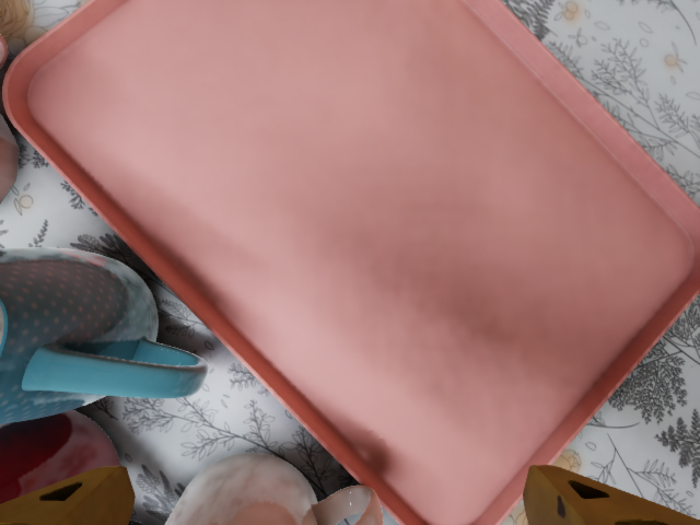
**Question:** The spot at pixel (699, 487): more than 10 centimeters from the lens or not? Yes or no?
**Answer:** yes

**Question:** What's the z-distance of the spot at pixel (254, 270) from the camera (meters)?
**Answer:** Maybe 0.250 meters.

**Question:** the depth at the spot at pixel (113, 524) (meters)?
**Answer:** The depth is 0.094 meters.

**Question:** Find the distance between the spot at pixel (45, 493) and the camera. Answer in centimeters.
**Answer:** Roughly 8.6 centimeters from the viewpoint.

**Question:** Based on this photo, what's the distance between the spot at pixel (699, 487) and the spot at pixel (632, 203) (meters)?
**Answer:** Estimated: 0.184 meters.

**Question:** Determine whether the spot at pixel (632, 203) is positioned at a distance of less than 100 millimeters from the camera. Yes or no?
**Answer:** no

